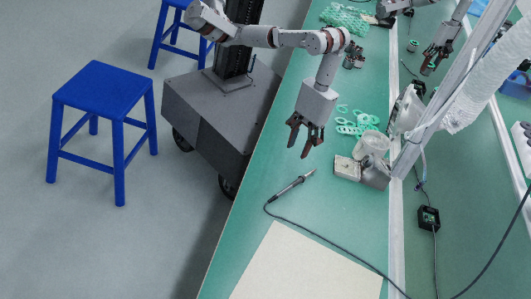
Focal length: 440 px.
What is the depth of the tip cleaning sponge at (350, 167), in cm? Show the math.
True span ≈ 7.0 cm
Edge pixels: (336, 162), (359, 170)
Apparent span = √((359 - 336)² + (170 - 162)²) = 24 px
Depth = focal length · true span / apparent span = 440 · 7.0 / 24 = 128.3 cm
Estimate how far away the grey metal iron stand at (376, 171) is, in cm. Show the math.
True span ≈ 9.7 cm
Edge pixels: (360, 165), (391, 177)
Apparent span = √((391 - 360)² + (177 - 165)²) = 33 px
Depth = focal length · true span / apparent span = 440 · 9.7 / 33 = 129.3 cm
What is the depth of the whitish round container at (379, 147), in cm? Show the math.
True span ≈ 8.6 cm
Edge pixels: (358, 140), (384, 155)
Apparent span = √((384 - 358)² + (155 - 140)²) = 30 px
Depth = focal length · true span / apparent span = 440 · 8.6 / 30 = 126.1 cm
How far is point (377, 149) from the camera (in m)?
1.250
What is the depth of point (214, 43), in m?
2.796
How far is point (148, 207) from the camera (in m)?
1.935
